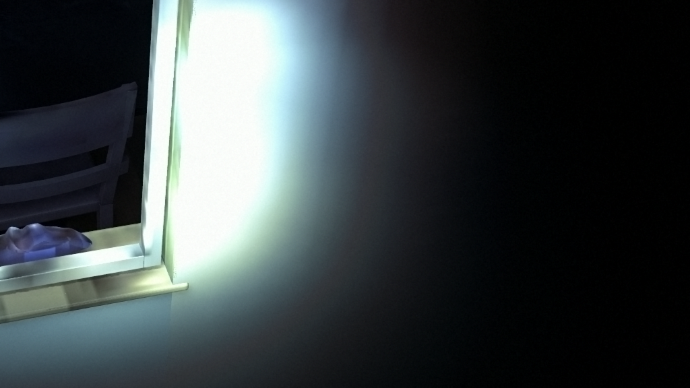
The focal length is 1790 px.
Prompt: which one is more distant the spot at (457, 383) or the spot at (381, 180)
Response: the spot at (457, 383)

Prompt: which one is more distant the spot at (85, 19) or the spot at (413, 159)
Response: the spot at (85, 19)

Prompt: which one is more distant the spot at (23, 245) or the spot at (131, 60)
Response: the spot at (131, 60)

Prompt: Find the depth of the spot at (507, 198).
Response: 4.0 m

Prompt: Give me the direct distance from the spot at (457, 383) to the spot at (413, 159).
Response: 0.9 m

